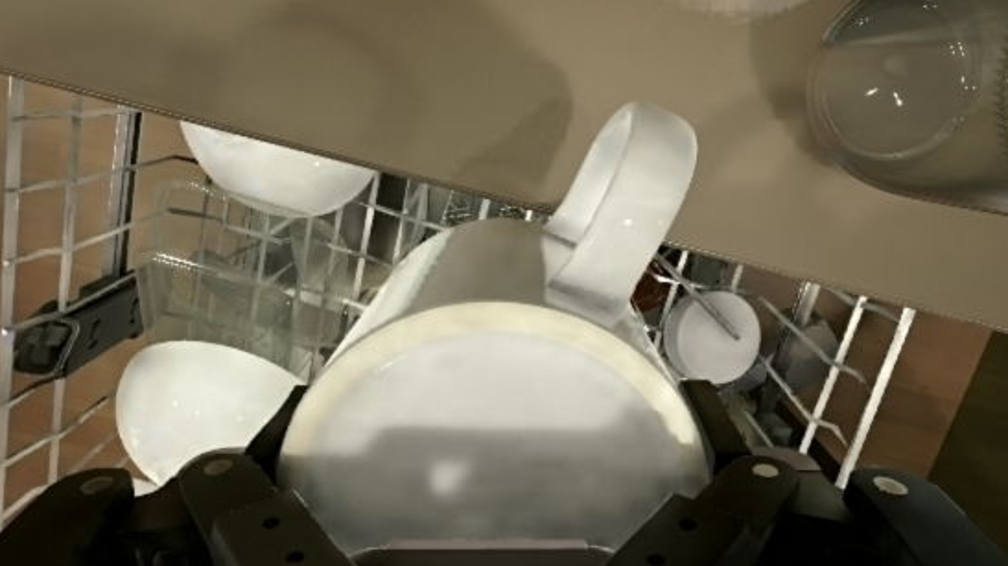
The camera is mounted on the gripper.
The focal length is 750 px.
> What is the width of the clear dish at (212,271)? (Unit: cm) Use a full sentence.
The clear dish at (212,271) measures 14.2 centimeters across.
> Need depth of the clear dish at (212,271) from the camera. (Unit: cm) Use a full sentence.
Measured from the camera, the clear dish at (212,271) is 47.7 centimeters away.
